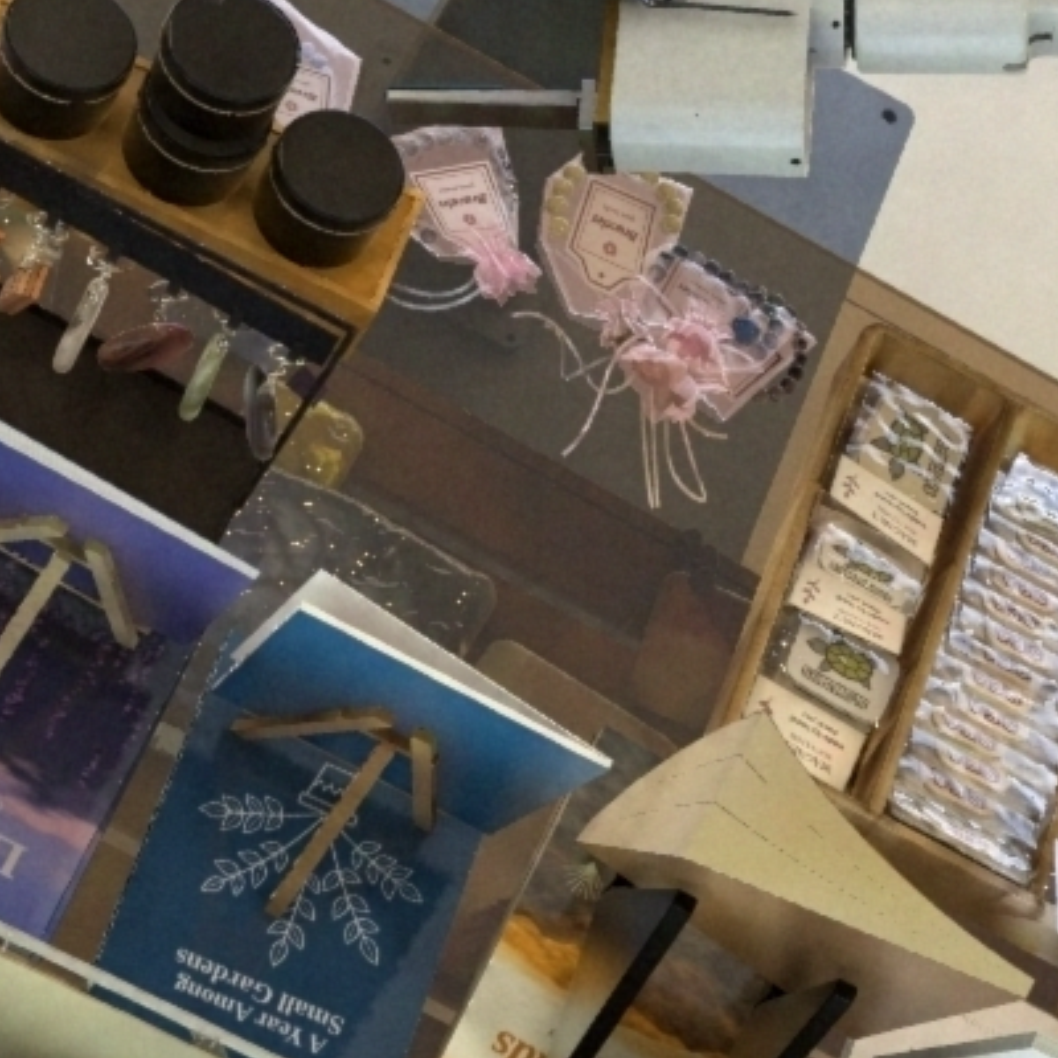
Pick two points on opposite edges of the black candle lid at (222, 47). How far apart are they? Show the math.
Actual size ≈ 6.7 cm
Edges: (164, 18), (293, 83)
Size in the image = √((293 − 164)² + (83 − 18)²) = 144 px
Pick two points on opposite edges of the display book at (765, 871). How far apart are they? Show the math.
Actual size ≈ 16.6 cm
Edges: (658, 764), (917, 1023)
Size in the image = √((917 − 658)² + (1023 − 764)²) = 366 px
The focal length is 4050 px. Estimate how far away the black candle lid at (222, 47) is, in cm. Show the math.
Distance = focal length × actual size / size in the image = 4050 × 6.7 / 144 = 188.4 cm
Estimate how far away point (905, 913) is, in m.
1.64
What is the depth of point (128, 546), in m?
1.71
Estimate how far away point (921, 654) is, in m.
2.01
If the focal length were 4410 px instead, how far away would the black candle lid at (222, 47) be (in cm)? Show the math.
Distance = focal length × actual size / size in the image = 4410 × 6.7 / 144 = 205.2 cm
